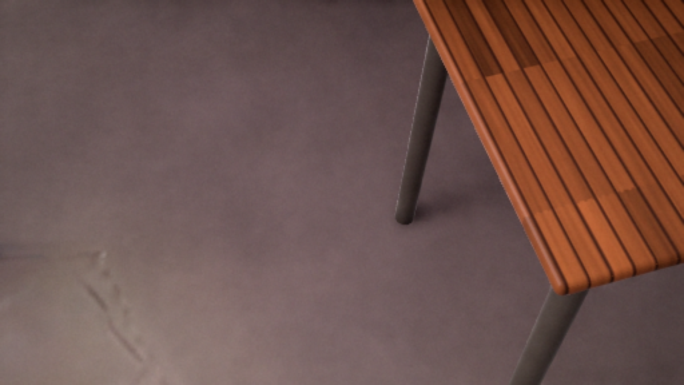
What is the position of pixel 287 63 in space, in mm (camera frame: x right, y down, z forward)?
(-91, -217, 1242)

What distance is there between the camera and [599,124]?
0.55 m

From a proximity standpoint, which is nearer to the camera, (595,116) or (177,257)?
(595,116)

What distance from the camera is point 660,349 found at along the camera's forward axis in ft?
3.06

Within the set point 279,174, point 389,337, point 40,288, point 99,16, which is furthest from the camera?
point 99,16

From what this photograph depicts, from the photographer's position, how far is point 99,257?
1.04 metres

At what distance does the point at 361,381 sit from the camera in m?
0.92

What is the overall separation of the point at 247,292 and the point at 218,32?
0.51 m

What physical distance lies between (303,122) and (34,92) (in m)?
0.46

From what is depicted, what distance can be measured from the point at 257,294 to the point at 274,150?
24.7 centimetres

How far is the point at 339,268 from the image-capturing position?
3.335 ft

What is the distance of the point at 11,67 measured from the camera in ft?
4.14

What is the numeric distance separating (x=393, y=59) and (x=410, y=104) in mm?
105

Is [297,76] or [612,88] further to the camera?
[297,76]

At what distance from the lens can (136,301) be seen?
1.00 m

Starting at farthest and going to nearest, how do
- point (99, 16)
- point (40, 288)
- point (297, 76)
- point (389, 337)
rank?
1. point (99, 16)
2. point (297, 76)
3. point (40, 288)
4. point (389, 337)

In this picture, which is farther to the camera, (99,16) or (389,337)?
(99,16)

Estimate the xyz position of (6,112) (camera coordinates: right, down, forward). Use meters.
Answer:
(-0.549, -0.130, 1.204)

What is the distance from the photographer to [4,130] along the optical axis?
3.879 ft

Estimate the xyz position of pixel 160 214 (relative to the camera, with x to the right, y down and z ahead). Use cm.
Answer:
(-26.5, 3.2, 107.8)

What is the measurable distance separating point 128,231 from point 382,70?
0.48 metres

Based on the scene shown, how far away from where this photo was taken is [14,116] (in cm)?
119.8

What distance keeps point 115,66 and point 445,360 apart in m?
0.74
